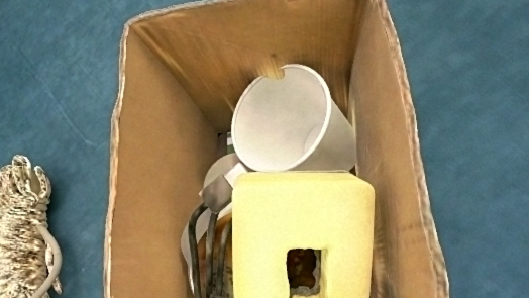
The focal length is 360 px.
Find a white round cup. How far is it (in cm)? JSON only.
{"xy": [291, 124], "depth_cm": 28.8}
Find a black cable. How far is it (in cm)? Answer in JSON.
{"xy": [217, 189], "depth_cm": 19.9}
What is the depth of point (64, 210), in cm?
35.4
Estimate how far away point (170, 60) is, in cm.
22.7
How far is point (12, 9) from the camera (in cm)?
44.2
